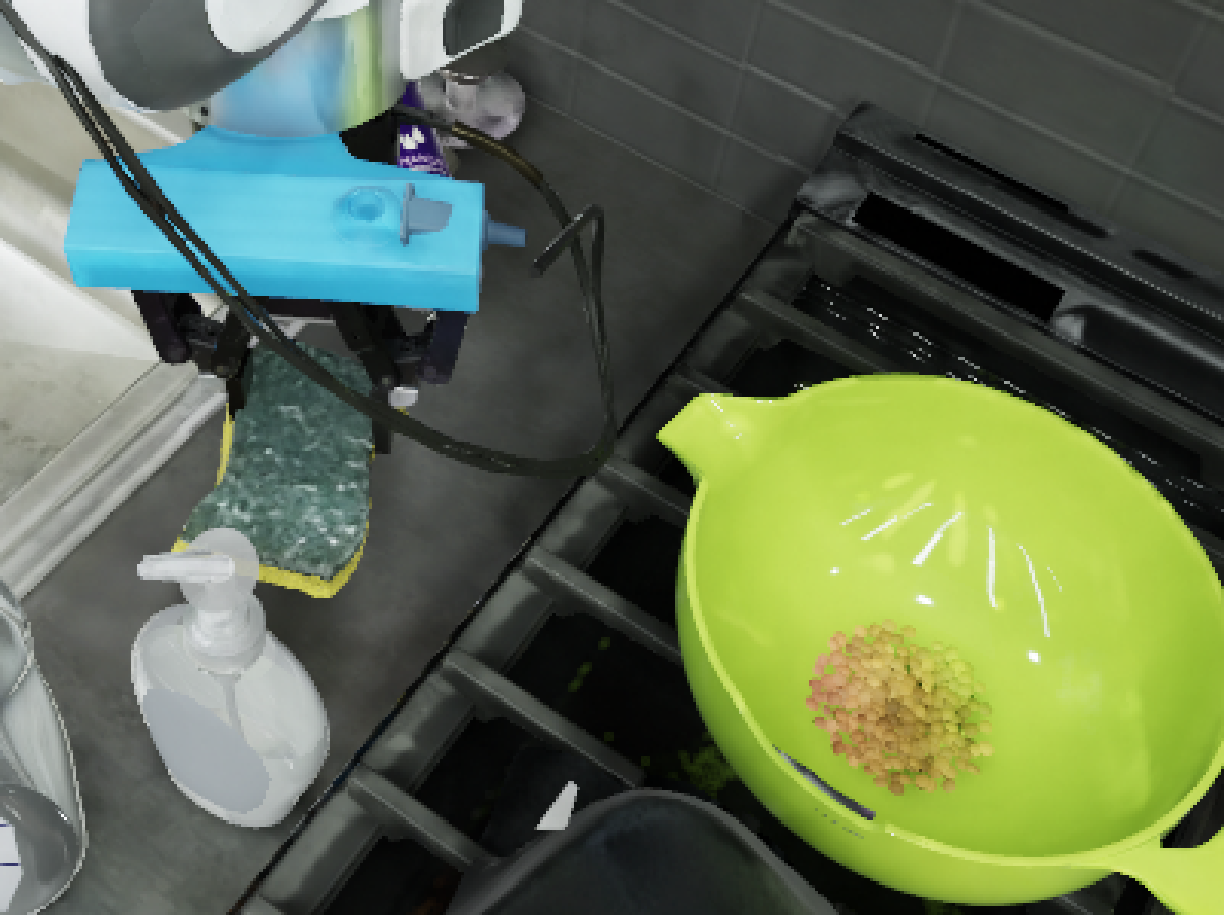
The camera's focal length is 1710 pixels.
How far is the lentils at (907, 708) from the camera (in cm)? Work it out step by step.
Real size ≈ 6.2 cm
Edges: (830, 649), (970, 757)
Apparent size = √((970 - 830)² + (757 - 649)²) = 177 px
Depth = focal length × real size / apparent size = 1710 × 6.2 / 177 = 59.9 cm
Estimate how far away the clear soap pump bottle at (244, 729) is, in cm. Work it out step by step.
Real size ≈ 9.0 cm
Edges: (143, 628), (304, 789)
Apparent size = √((304 - 143)² + (789 - 628)²) = 228 px
Depth = focal length × real size / apparent size = 1710 × 9.0 / 228 = 67.5 cm
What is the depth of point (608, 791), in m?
0.618
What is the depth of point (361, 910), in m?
0.634
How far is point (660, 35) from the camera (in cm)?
91.6
